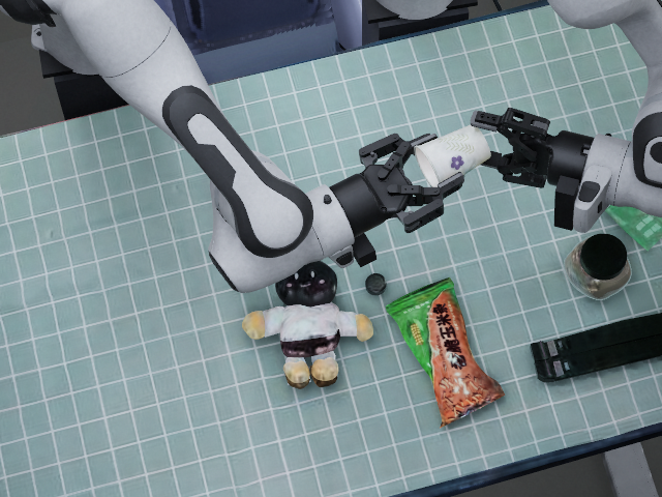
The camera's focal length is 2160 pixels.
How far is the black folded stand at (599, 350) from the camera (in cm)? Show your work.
Actual size ≈ 6.2 cm
Endpoints: (595, 328), (604, 369)
Size in the image = √((604 - 595)² + (369 - 328)²) = 42 px
Depth = focal length · actual size / size in the image = 2160 · 6.2 / 42 = 318.9 cm
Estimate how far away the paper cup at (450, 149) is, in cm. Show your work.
Actual size ≈ 5.3 cm
Endpoints: (444, 135), (460, 171)
Size in the image = √((460 - 444)² + (171 - 135)²) = 39 px
Depth = focal length · actual size / size in the image = 2160 · 5.3 / 39 = 293.5 cm
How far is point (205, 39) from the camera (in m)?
3.436
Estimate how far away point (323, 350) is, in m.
3.048
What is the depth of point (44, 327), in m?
3.109
